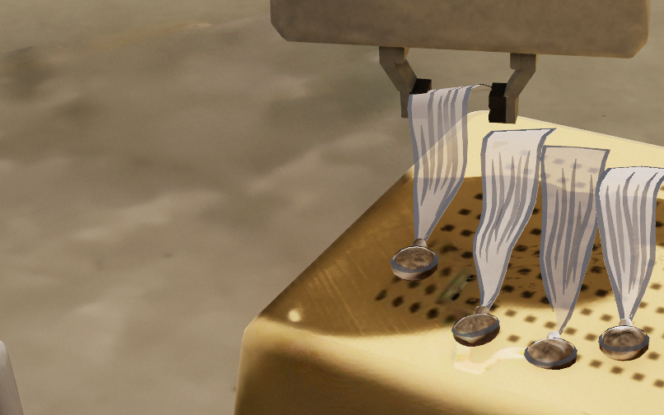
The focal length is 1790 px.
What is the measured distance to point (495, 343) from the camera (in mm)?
861

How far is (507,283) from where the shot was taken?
908mm

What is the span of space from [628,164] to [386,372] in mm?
244

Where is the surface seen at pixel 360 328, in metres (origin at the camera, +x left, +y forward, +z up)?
(-0.014, 0.876, -0.059)

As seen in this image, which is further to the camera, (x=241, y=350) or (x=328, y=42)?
(x=328, y=42)

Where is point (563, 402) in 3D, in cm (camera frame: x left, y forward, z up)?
(-10.6, 81.8, -8.9)

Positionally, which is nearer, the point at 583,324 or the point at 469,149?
the point at 583,324

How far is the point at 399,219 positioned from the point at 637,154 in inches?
6.12

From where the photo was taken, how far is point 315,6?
0.947 m

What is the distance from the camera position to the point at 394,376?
0.845 metres

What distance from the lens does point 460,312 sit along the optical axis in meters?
0.886

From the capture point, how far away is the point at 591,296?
896 millimetres

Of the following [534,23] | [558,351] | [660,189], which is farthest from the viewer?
[660,189]

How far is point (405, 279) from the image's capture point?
0.847m

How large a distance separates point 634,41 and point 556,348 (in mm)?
178

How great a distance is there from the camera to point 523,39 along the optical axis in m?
0.932

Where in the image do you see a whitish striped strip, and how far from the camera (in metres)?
[440, 163], 0.925 metres

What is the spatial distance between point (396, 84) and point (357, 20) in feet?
0.148
